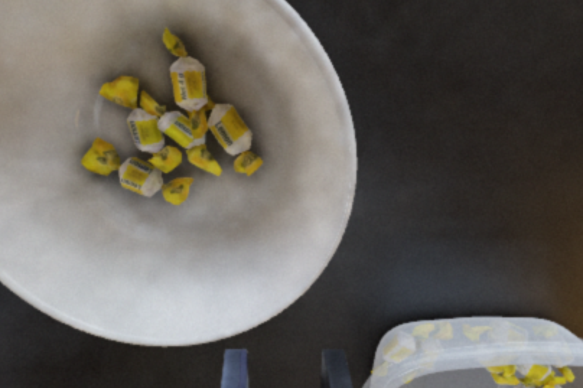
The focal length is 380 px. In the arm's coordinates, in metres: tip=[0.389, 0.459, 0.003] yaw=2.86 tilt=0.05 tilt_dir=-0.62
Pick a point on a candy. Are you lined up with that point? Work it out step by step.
Candy: at (246, 163)
Going straight down, the gripper lands at: (284, 302)
Gap right in the image ≈ -0.021 m
Gap up in the image ≈ 0.044 m
Image right, in the arm's axes = (cos(yaw), sin(yaw)) = (cos(2.86), sin(2.86)) = (-0.961, 0.278)
Image up, in the arm's axes = (-sin(yaw), cos(yaw)) = (-0.278, -0.961)
Move = gap right · image right + gap up · image up = -0.021 · (-0.961, 0.278) + 0.044 · (-0.278, -0.961) = (0.008, -0.048) m
Target = tip + move = (0.389, 0.459) + (0.008, -0.048) = (0.397, 0.411) m
Distance to move = √(0.008² + (-0.048)²) = 0.049 m
Lined up (within 0.02 m)? 0.049 ≥ 0.02, so no
